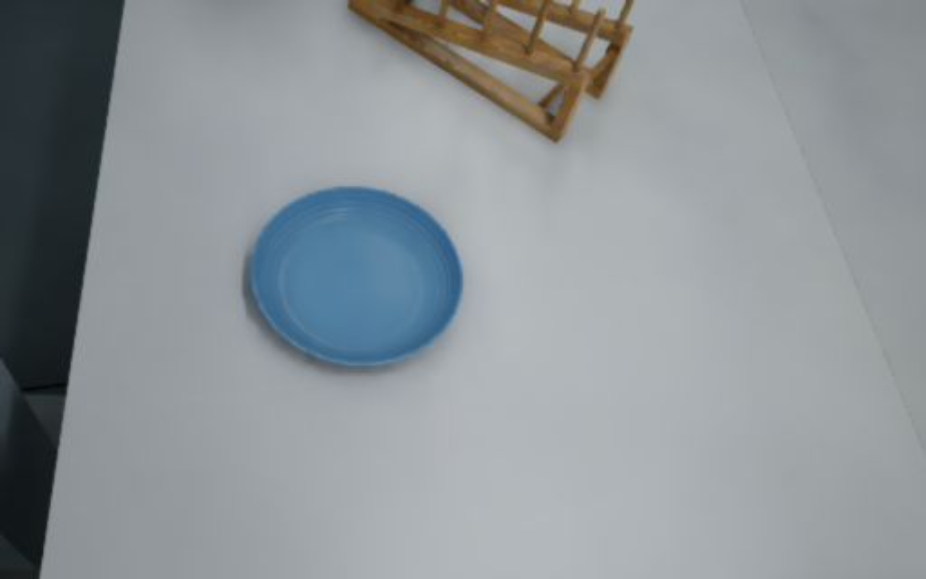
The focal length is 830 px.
Can I get the width of the blue plate located at (387, 283)? Give it in cm. 19.9 cm
Quick one: depth of the blue plate located at (387, 283)? Give it in cm. 79.8 cm
The wooden plate rack located at (529, 47) — depth? Give it in cm. 88.7 cm
